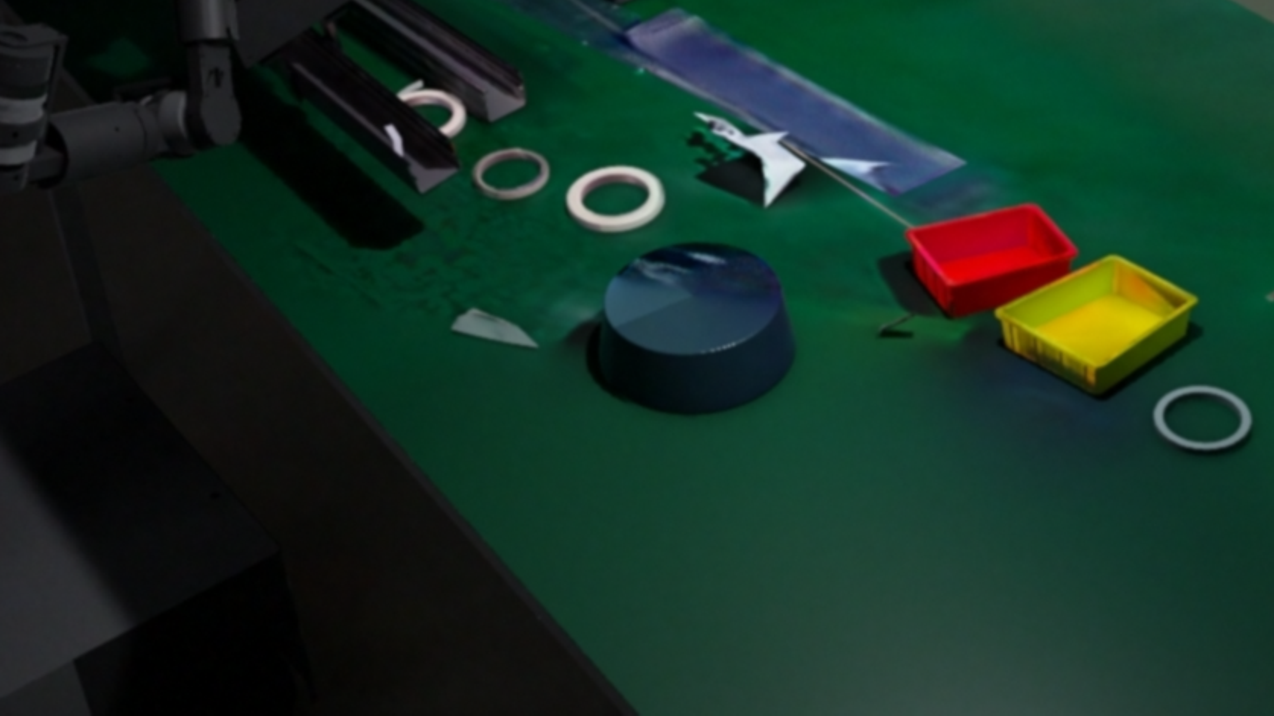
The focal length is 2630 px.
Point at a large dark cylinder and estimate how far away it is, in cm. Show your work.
Pixel: (722, 342)
Opposite edges: (602, 328), (793, 328)
Apparent size = 793 − 602 = 191 px
True size ≈ 19.5 cm
Distance from the camera = focal length × true size ÷ apparent size = 2630 × 19.5 ÷ 191 = 268.5 cm
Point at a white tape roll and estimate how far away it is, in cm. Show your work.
Pixel: (636, 221)
Opposite edges: (567, 199), (664, 199)
Apparent size = 664 − 567 = 97 px
True size ≈ 10.9 cm
Distance from the camera = focal length × true size ÷ apparent size = 2630 × 10.9 ÷ 97 = 295.5 cm
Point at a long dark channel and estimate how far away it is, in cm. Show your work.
Pixel: (330, 82)
Opposite edges: (347, 135), (387, 88)
Apparent size = √((387 − 347)² + (135 − 88)²) = 62 px
True size ≈ 7.1 cm
Distance from the camera = focal length × true size ÷ apparent size = 2630 × 7.1 ÷ 62 = 301.2 cm
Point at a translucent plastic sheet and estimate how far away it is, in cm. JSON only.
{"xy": [780, 102], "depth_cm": 307.3}
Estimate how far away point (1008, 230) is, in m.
2.799
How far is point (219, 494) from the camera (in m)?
3.326
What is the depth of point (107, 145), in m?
2.706
